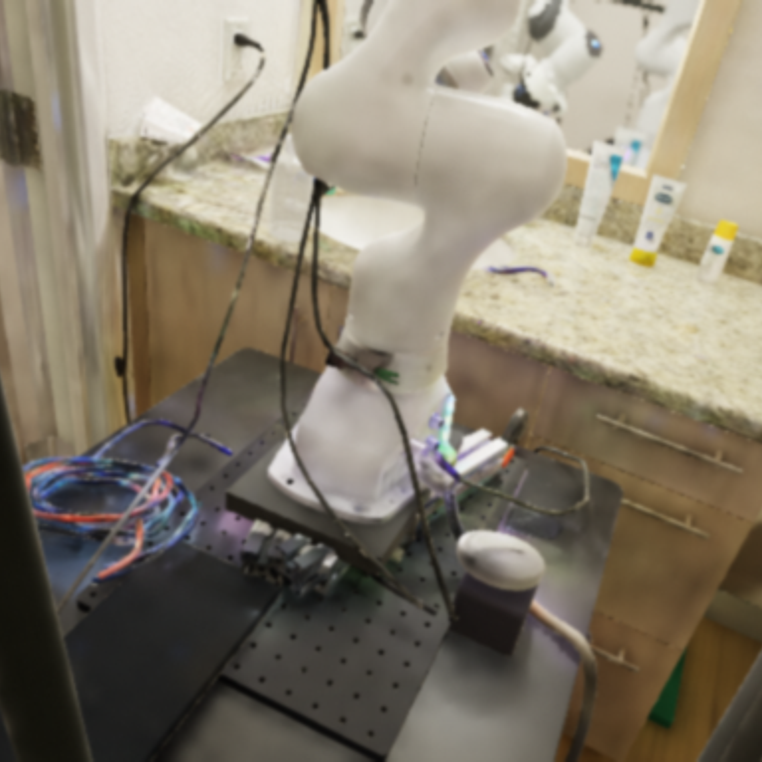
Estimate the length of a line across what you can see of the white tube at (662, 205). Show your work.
Actual size ~ 13.5 cm
Edge pixels: (649, 251), (670, 178)
Size in the image = sqrt((670 - 649)**2 + (251 - 178)**2) = 76 px
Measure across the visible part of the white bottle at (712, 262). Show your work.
Actual size ~ 8.7 cm
Edge pixels: (704, 283), (722, 238)
Size in the image = sqrt((722 - 704)**2 + (283 - 238)**2) = 48 px
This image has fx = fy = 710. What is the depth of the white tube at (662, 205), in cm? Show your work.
Depth = focal length * actual size / size in the image = 710 * 13.5 / 76 = 126.1 cm
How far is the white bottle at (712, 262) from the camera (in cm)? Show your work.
Depth = focal length * actual size / size in the image = 710 * 8.7 / 48 = 128.7 cm
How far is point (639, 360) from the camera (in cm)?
102.2
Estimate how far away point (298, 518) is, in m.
0.69
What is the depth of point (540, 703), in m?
0.65
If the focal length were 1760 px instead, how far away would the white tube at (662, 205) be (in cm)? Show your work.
Depth = focal length * actual size / size in the image = 1760 * 13.5 / 76 = 312.6 cm
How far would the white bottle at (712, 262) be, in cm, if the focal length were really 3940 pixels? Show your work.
Depth = focal length * actual size / size in the image = 3940 * 8.7 / 48 = 714.1 cm
